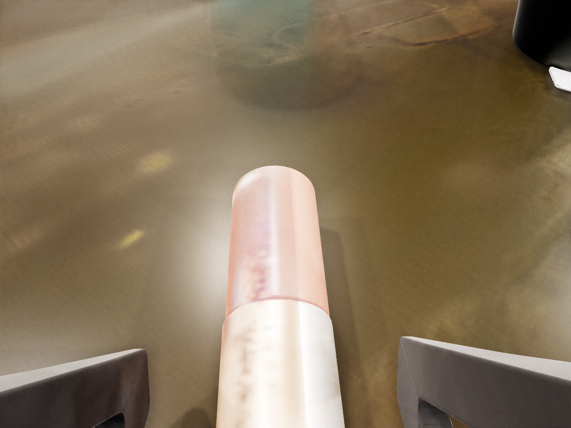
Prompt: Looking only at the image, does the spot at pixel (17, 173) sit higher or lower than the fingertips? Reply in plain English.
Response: In the image, the spot at pixel (17, 173) appears higher than the fingertips.

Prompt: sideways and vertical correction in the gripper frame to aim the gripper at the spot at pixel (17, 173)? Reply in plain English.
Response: Move 9.5 cm to the left and 3.6 cm up.

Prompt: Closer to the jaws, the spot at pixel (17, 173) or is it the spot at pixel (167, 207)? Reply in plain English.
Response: My pick is the spot at pixel (167, 207).

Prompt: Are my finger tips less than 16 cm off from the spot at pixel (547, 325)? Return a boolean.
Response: True

